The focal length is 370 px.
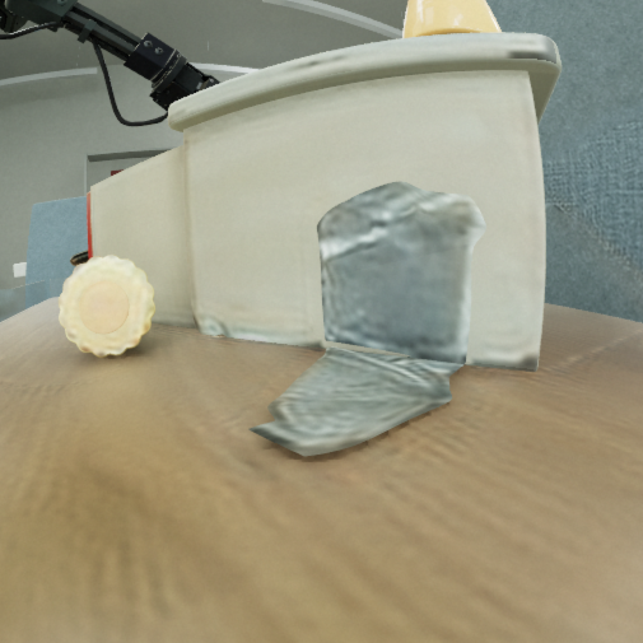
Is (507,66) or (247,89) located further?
(247,89)

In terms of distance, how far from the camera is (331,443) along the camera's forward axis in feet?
0.202

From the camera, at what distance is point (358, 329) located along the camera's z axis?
0.389 ft

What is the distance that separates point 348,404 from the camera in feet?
0.261

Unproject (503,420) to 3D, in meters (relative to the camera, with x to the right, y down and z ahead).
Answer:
(0.039, 0.021, 0.070)

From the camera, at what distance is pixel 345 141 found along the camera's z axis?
0.354 ft

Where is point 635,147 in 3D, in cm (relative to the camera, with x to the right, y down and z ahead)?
(20.8, -11.6, 15.9)

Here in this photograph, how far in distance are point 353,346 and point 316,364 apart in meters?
0.018

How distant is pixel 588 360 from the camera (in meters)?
0.105

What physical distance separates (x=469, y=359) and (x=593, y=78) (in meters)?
0.248

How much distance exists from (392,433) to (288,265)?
7.5 centimetres

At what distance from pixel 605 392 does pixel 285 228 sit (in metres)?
0.113

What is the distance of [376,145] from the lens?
0.104m

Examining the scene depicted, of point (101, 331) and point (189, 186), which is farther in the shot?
point (189, 186)

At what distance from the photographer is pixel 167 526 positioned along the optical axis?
4.1cm

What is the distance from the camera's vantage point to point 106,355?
0.116 metres

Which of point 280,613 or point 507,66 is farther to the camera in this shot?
point 507,66

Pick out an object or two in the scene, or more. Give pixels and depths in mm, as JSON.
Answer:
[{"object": "silver duct tape", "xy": [411, 290], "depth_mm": 109}, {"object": "rounded cone", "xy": [438, 0], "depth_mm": 80}, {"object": "box", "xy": [457, 138], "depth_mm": 93}]
